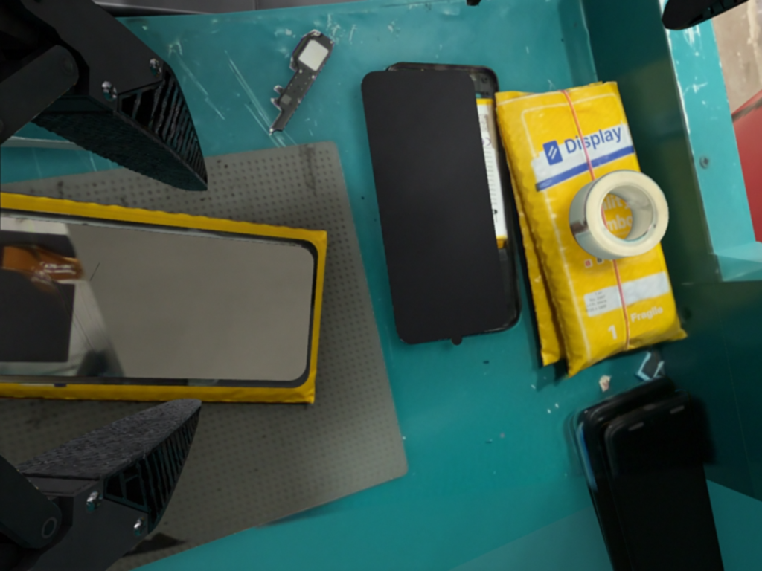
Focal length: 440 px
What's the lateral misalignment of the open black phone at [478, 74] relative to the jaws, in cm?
Close to 13.0 cm right.
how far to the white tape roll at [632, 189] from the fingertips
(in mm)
The fingertips are 234 mm from the white tape roll at [632, 189].
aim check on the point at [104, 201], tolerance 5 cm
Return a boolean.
False
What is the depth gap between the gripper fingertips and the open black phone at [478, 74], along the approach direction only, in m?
0.082 m.
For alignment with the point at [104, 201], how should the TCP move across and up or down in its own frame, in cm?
The alignment correction needed for the point at [104, 201] in the gripper frame is 6.2 cm left and 4.6 cm up.
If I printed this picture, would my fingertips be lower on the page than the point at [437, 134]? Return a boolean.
True.
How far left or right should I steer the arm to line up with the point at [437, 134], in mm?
For the point at [437, 134]: 105 mm right.
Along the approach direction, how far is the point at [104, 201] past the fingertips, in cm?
Roughly 1.6 cm ahead of the tips.
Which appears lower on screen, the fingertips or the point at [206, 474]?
The point at [206, 474] is lower in the picture.
